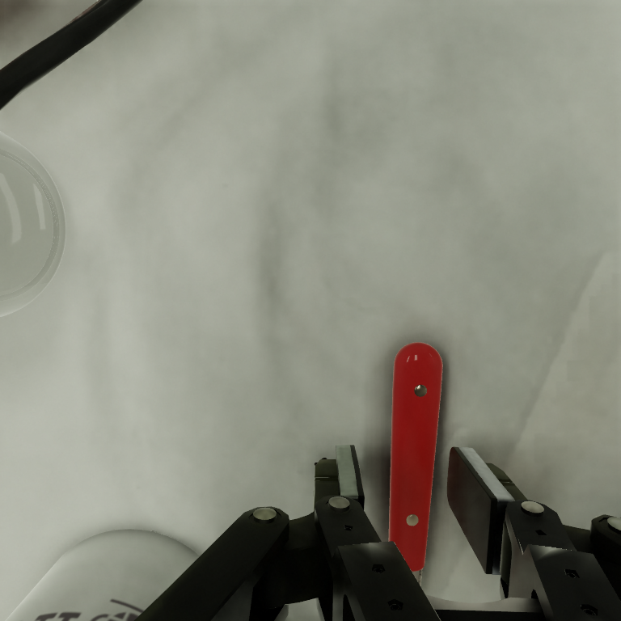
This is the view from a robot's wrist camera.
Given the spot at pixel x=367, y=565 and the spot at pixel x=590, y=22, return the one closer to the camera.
The spot at pixel x=367, y=565 is the nearer one.

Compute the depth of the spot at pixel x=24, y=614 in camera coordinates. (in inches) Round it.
Around 6 inches.

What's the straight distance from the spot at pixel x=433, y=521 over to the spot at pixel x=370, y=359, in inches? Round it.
The distance is about 3 inches.

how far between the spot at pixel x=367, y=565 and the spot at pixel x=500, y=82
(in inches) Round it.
Close to 6 inches.

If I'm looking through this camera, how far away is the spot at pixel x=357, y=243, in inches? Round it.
7 inches or so.

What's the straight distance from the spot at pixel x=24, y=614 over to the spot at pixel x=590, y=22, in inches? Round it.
They're about 11 inches apart.

